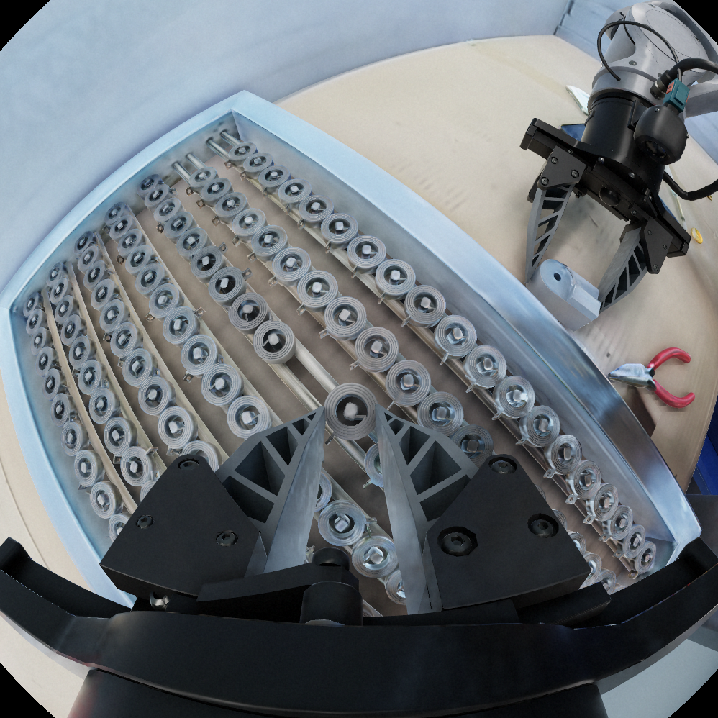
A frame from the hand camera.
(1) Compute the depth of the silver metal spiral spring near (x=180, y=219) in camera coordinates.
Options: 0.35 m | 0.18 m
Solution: 0.18 m
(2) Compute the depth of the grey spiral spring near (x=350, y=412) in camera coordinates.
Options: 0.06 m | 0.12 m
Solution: 0.12 m
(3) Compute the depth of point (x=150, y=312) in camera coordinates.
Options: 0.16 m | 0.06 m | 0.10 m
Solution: 0.16 m
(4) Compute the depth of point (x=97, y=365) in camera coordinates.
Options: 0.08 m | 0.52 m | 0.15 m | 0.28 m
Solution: 0.15 m
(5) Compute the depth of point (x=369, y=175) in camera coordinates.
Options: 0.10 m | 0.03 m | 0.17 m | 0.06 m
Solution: 0.17 m
